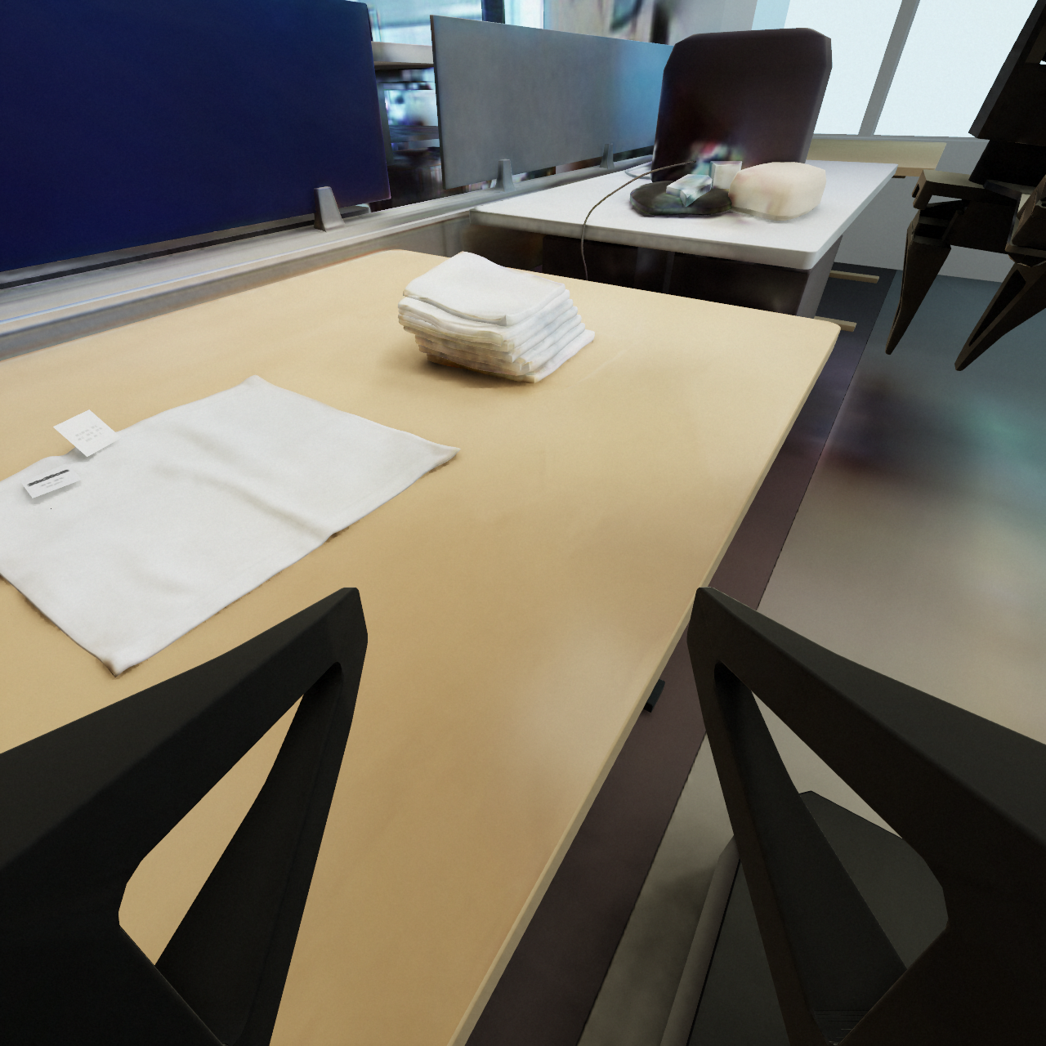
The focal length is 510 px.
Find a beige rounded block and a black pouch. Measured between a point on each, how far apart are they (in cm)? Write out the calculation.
Beige rounded block: at (762, 190), depth: about 108.3 cm
Black pouch: at (708, 204), depth: about 112.3 cm
Offset across the image: about 9.8 cm
Depth offset = 112.3 - 108.3 = 4.0 cm
Total distance = sqrt(offset across the image^2 + depth offset^2) = sqrt(9.8^2 + 4.0^2) = 10.6 cm
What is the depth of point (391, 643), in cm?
31.6
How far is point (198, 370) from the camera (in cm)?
63.1
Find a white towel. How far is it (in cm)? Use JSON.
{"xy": [130, 521], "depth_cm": 40.5}
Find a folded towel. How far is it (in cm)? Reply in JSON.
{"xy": [480, 300], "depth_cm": 60.0}
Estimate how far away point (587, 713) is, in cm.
27.9
